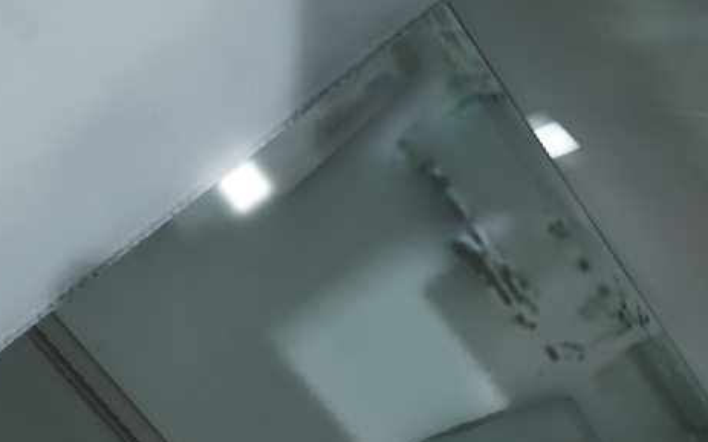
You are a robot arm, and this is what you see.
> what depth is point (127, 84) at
2.9 inches
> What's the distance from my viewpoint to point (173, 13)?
2.8 inches
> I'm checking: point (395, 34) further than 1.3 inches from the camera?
Yes
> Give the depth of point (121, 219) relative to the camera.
3.0 inches
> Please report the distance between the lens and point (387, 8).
2.8 inches
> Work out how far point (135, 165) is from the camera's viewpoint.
3.0 inches
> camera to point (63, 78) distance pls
2.9 inches
